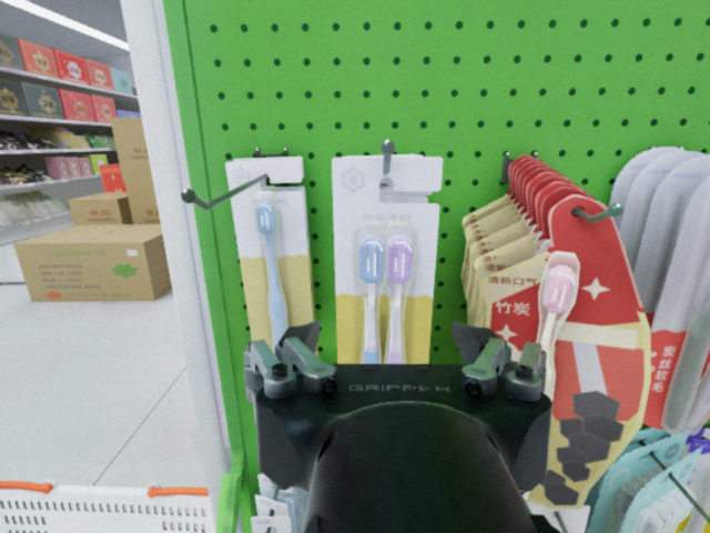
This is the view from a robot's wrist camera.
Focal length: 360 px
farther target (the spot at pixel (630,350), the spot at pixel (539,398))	The spot at pixel (630,350).
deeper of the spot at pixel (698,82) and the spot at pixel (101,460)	The spot at pixel (101,460).
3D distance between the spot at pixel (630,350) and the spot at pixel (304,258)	9.7 in.
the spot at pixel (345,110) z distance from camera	12.5 in.
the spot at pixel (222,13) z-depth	11.6 in.
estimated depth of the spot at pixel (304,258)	13.1 in.
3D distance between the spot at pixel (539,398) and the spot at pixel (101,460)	49.2 in.
